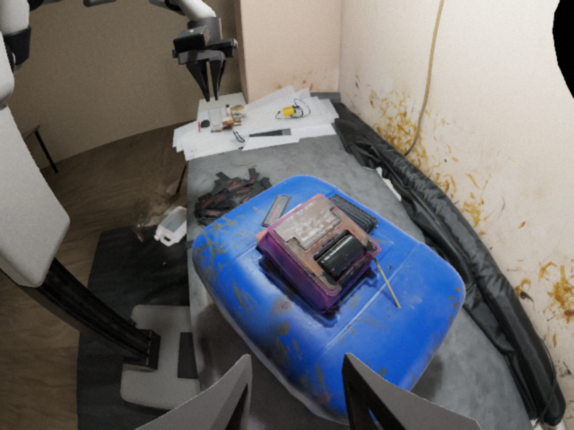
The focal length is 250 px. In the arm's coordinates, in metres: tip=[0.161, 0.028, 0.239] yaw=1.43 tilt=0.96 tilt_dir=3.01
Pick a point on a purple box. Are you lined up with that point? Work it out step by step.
Purple box: at (308, 256)
Spot straight below the gripper: (294, 386)
Gap right in the image ≈ 0.015 m
Gap up in the image ≈ 0.110 m
Image right, in the arm's axes = (cos(yaw), sin(yaw)) = (cos(1.43), sin(1.43)) = (0.140, 0.990)
Image up, in the arm's axes = (-sin(yaw), cos(yaw)) = (-0.990, 0.140)
Move = gap right × image right + gap up × image up = 0.015 × (0.140, 0.990) + 0.110 × (-0.990, 0.140) = (-0.107, 0.030) m
Target = tip + move = (0.161, 0.028) + (-0.107, 0.030) = (0.054, 0.058) m
Length of the move = √((-0.107)² + 0.030²) = 0.111 m
Lined up (within 0.02 m)? 0.111 ≥ 0.02, so no
